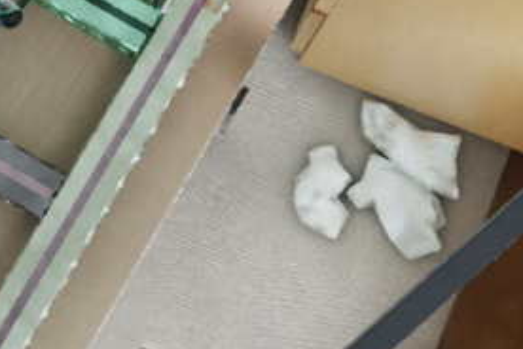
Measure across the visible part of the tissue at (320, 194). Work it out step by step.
Real size ≈ 11.2 cm
Edge pixels: (317, 231), (326, 146)
Apparent size = √((326 − 317)² + (231 − 146)²) = 85 px
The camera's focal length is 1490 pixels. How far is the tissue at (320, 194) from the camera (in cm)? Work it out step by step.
Depth = focal length × real size / apparent size = 1490 × 11.2 / 85 = 196.3 cm
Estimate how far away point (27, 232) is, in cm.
116.5
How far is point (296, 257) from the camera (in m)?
1.956
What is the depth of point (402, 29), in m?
1.669
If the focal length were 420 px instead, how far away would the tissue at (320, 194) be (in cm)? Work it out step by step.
Depth = focal length × real size / apparent size = 420 × 11.2 / 85 = 55.3 cm
